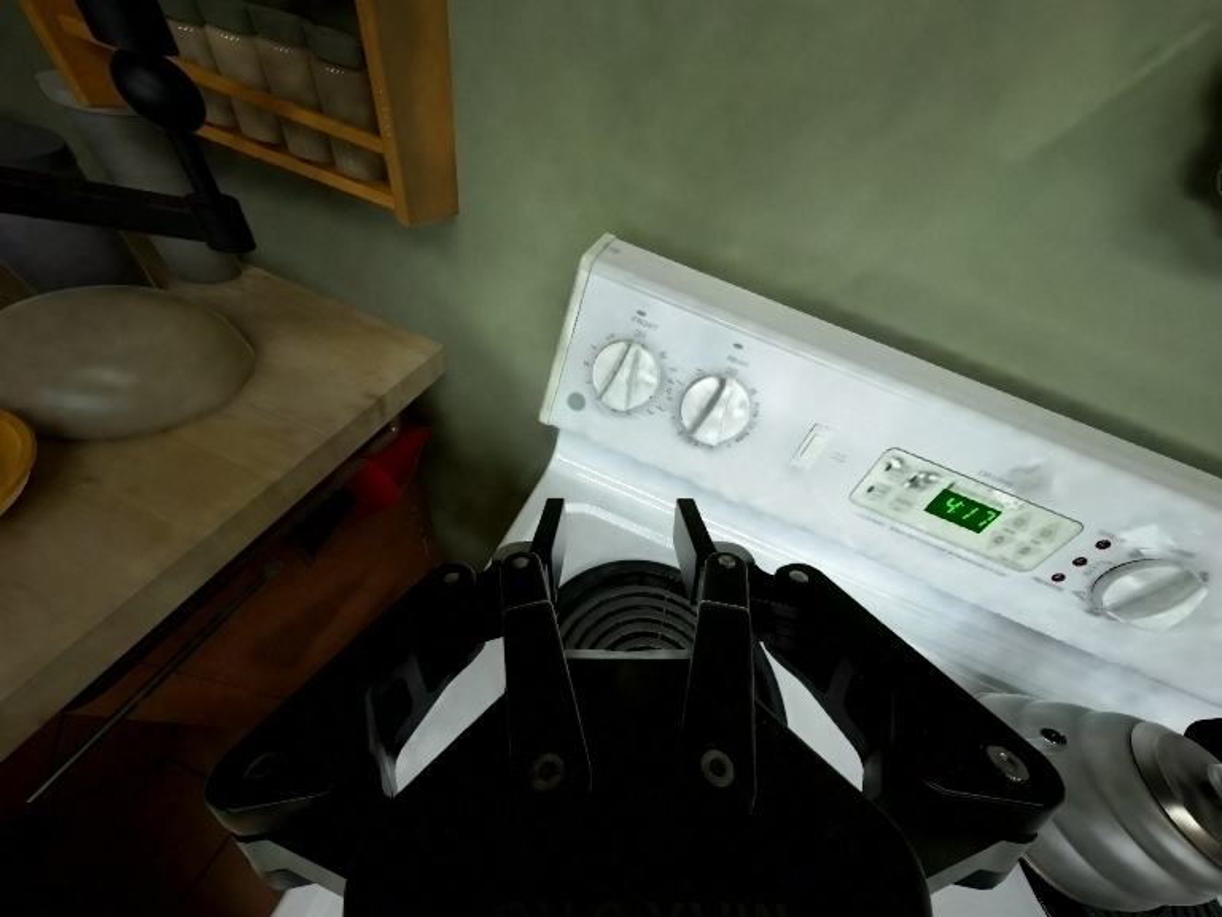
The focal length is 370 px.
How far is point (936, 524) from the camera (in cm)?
28.7
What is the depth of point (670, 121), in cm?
29.5
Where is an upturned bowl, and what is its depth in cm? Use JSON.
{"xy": [148, 335], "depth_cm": 35.3}
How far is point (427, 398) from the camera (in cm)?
63.7
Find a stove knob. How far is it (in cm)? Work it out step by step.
Location: (634, 384)
Edges: (613, 340), (639, 405)
Apparent span = √((639 − 613)² + (405 − 340)²) = 70 px
Real span ≈ 5.2 cm
Depth = focal length × real span / apparent span = 370 × 5.2 / 70 = 27.5 cm
